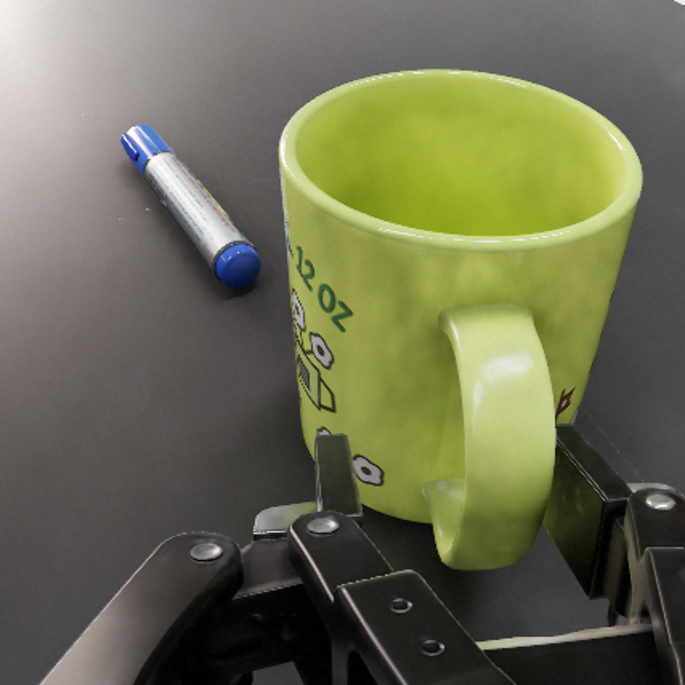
**Question:** I want to know how far the spot at pixel (202, 671) is from the spot at pixel (490, 328). [cm] Number only.
**Answer:** 8.4

**Question:** How far off is the whiteboard marker seen at (169, 174) from whoever took this picture? [cm] Number only.
**Answer:** 32.7

**Question:** Which is farther out, the spot at pixel (223, 37) or the spot at pixel (324, 262)?
**Answer:** spot at pixel (223, 37)

**Question:** Distance of the spot at pixel (202, 671) from camera < 17 cm?
**Answer:** yes

**Question:** I'd like the distance from the camera to the yellow green mug seen at (461, 199). [cm] Number only.
**Answer:** 23.7

**Question:** Please compute the straight-line distance between the whiteboard marker seen at (169, 174) and the yellow green mug seen at (461, 199). [cm] Number only.
**Answer:** 14.4

**Question:** What's the depth to the spot at pixel (318, 206)? [cm] Number only.
**Answer:** 16.3

